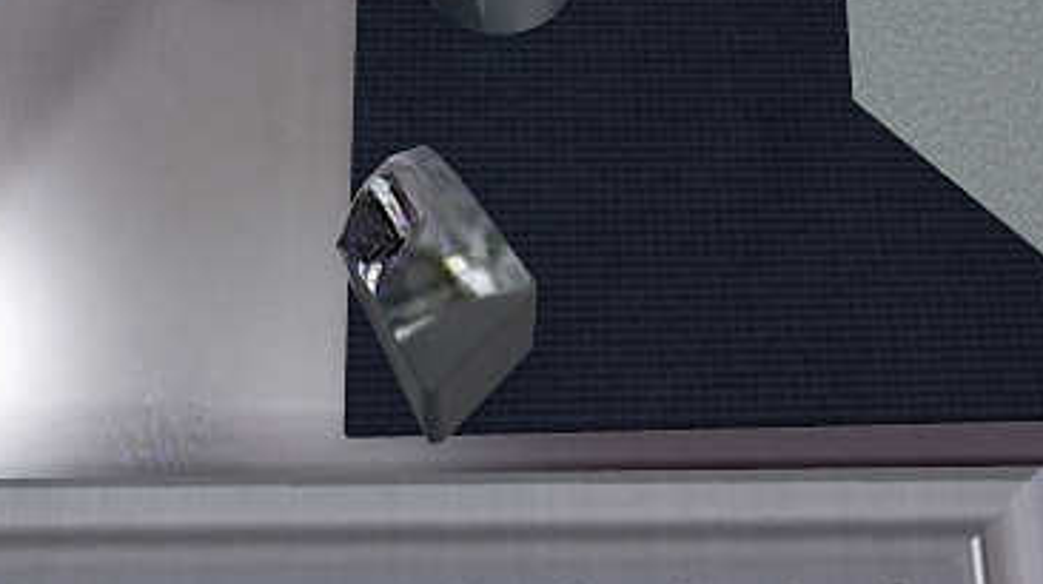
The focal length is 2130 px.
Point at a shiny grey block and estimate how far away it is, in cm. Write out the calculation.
Location: (414, 266)
Edge pixels: (383, 162), (493, 387)
Apparent size = sqrt((493 - 383)^2 + (387 - 162)^2) = 250 px
Actual size: about 14.1 cm
Distance from the camera = focal length * actual size / apparent size = 2130 * 14.1 / 250 = 120.1 cm
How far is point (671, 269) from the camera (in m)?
1.20
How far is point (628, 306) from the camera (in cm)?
118.9
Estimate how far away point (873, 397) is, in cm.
117.7
